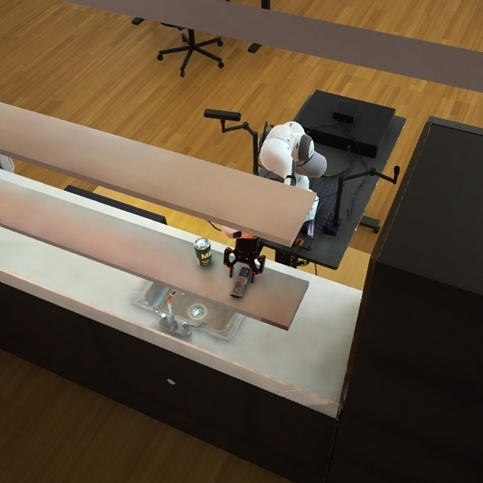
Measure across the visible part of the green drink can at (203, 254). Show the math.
Real size: about 10.9 cm
Edges: (200, 237), (206, 266)
Size in the image = sqrt((206 - 200)^2 + (266 - 237)^2) = 30 px
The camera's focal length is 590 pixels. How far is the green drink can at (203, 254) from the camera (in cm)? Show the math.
Distance from the camera = focal length * real size / size in the image = 590 * 10.9 / 30 = 214.4 cm
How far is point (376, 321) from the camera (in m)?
1.69
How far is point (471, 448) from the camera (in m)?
1.97
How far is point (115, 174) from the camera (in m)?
1.81
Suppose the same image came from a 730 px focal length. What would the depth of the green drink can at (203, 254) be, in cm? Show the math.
Distance from the camera = focal length * real size / size in the image = 730 * 10.9 / 30 = 265.2 cm
